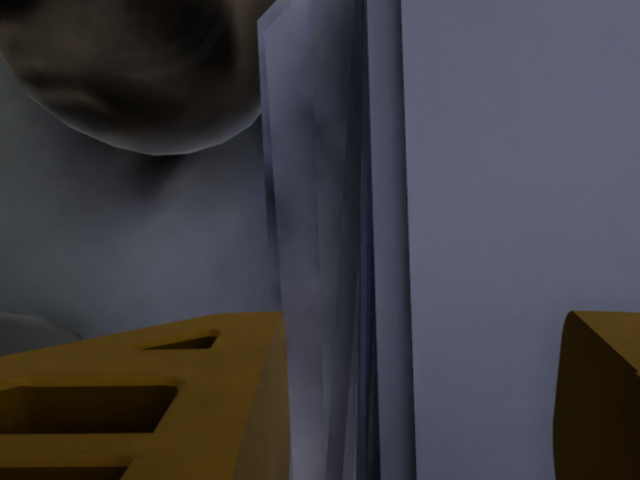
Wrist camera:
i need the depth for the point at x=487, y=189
126 millimeters
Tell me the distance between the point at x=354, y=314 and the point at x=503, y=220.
54 millimeters
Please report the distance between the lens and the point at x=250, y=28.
210 millimeters
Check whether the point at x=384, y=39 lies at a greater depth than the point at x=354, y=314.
no
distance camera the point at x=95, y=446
43 millimeters
